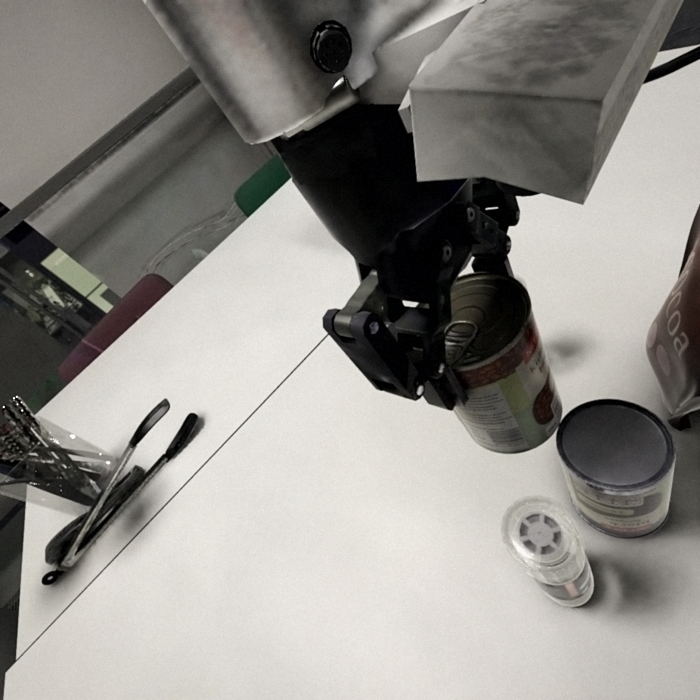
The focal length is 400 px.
[request] Depth comparison between pixel (183, 480) and the can @ (504, 418): which is farther?
[reply] pixel (183, 480)
[request] hey which is further back, the utensil @ (16, 446) or pixel (502, 221)
[reply] the utensil @ (16, 446)
[request] Give me the depth of pixel (202, 403). No need to be exact.
[reply] 77 cm
[request] distance from camera to pixel (32, 531)? No need to be exact.
[reply] 78 cm
[request] What depth would a depth sensor at the camera report for pixel (541, 18)? No need to be exact.
[reply] 8 cm
[request] Which is nearer to us in this shot, pixel (312, 267) or pixel (225, 226)?
[reply] pixel (312, 267)
